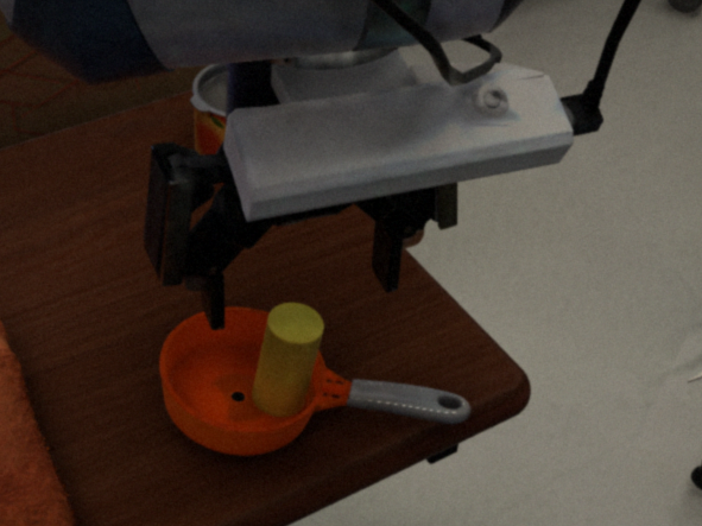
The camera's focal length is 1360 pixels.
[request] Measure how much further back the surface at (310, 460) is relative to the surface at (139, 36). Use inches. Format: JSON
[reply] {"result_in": 12.4}
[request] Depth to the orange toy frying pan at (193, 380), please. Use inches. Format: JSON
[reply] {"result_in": 29.4}
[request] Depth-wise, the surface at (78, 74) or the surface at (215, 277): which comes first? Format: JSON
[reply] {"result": "surface at (78, 74)"}
